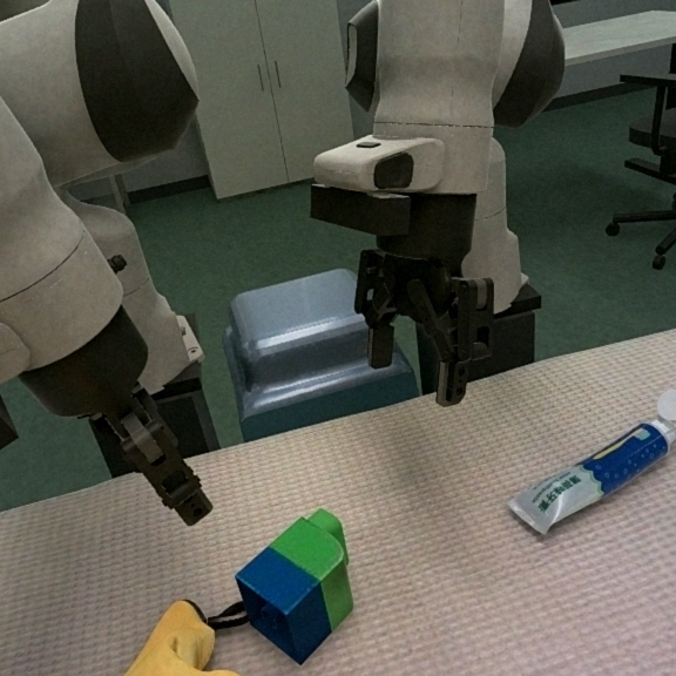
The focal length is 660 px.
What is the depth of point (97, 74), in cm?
36.0
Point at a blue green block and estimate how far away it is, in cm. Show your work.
Pixel: (298, 617)
Opposite edges: (243, 568), (327, 638)
Span in pixels = √((327 - 243)² + (638 - 568)²) = 109 px
True span ≈ 9.1 cm
Distance from the camera = focal length × true span / span in pixels = 660 × 9.1 / 109 = 55.1 cm
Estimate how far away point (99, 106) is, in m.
0.369
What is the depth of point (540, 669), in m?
0.500
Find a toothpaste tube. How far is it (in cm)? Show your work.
Pixel: (637, 448)
Opposite edges: (597, 451), (621, 486)
Span in pixels = √((621 - 597)² + (486 - 451)²) = 42 px
True span ≈ 3.8 cm
Distance from the camera = focal length × true span / span in pixels = 660 × 3.8 / 42 = 59.7 cm
